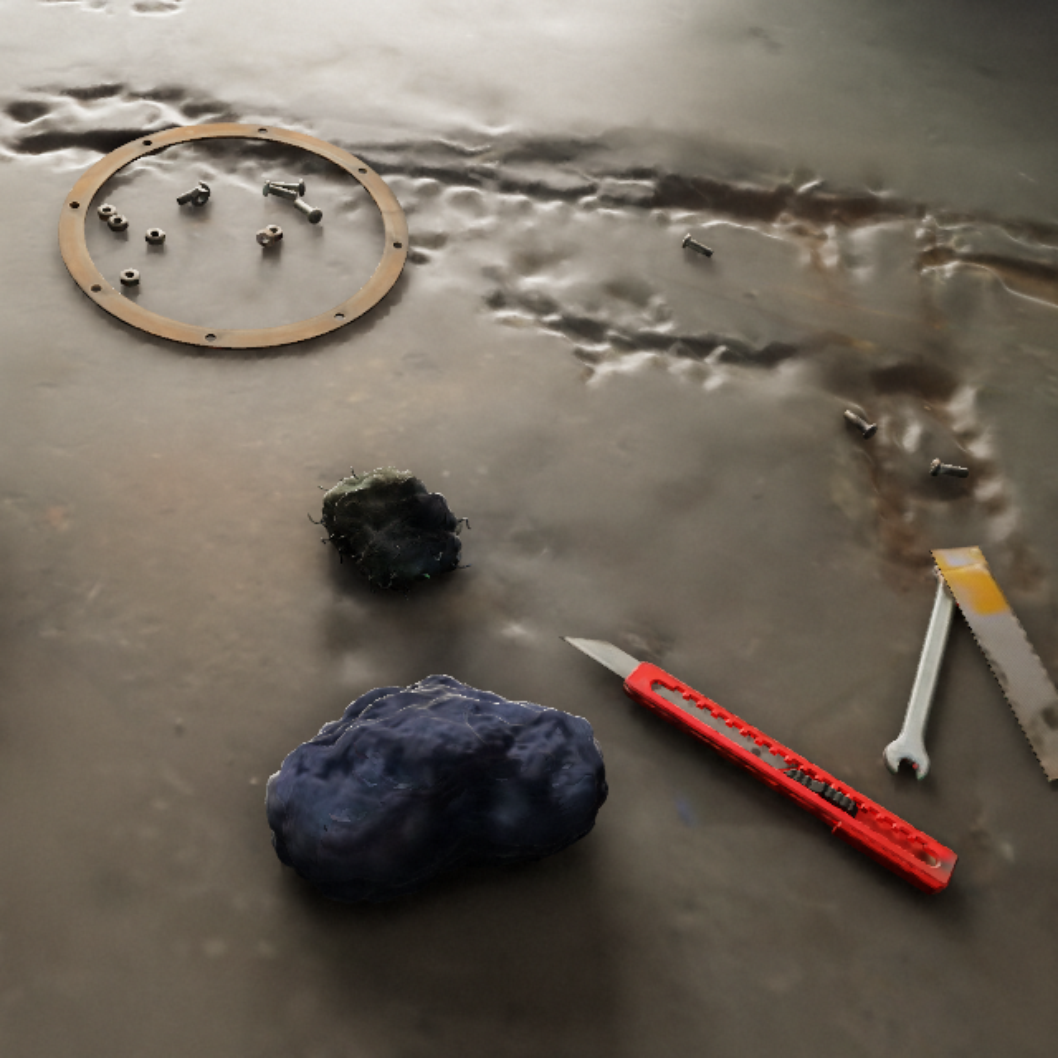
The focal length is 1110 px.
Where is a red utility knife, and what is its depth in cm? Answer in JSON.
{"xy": [756, 748], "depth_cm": 34.4}
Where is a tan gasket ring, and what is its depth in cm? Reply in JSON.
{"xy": [119, 308], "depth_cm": 42.3}
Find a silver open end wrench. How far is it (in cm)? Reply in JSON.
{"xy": [939, 619], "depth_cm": 39.1}
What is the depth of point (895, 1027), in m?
0.304
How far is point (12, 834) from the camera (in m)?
0.302
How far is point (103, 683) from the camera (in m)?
0.333
